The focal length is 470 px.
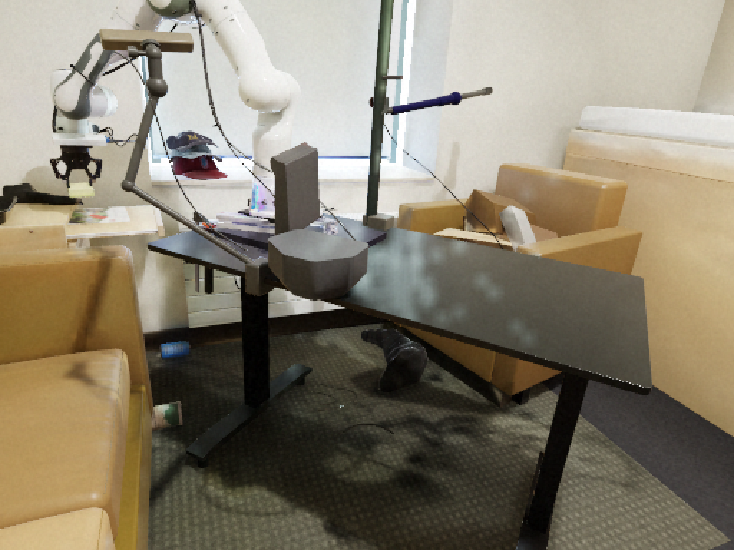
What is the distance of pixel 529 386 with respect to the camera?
1841mm

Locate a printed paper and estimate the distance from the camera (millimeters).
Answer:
(103,215), 1624 millimeters

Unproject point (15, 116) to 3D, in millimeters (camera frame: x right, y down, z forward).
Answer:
(-1226, -552, 1623)

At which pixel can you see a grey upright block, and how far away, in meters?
(304,201), 1.159 meters

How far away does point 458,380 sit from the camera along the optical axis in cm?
206.3

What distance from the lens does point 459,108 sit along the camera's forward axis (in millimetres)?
2267

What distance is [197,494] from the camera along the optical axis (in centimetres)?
139.8

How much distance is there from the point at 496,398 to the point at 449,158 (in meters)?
1.19

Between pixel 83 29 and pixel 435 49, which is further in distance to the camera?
pixel 435 49

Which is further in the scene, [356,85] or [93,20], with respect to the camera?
[356,85]

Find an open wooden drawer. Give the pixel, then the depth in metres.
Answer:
(141, 225), 1.551 metres

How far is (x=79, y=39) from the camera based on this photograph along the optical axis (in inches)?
63.58

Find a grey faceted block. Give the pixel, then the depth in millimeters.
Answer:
(303, 264), 930 millimeters

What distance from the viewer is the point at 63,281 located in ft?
4.09

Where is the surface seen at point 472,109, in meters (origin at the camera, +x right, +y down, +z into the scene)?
(0.519, -0.816, 2.297)

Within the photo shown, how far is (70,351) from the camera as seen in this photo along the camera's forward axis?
4.332 feet

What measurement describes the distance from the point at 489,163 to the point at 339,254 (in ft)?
5.67

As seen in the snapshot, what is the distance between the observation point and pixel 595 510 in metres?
1.44

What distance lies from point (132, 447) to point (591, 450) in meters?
1.51

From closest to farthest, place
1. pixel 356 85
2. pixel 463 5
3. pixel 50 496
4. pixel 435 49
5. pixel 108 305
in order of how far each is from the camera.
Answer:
pixel 50 496, pixel 108 305, pixel 463 5, pixel 435 49, pixel 356 85

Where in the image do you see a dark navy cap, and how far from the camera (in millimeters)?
(178,141), 1945 millimeters

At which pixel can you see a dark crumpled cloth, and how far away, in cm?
[404,354], 201.6 cm

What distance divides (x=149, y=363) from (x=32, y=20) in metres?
1.33
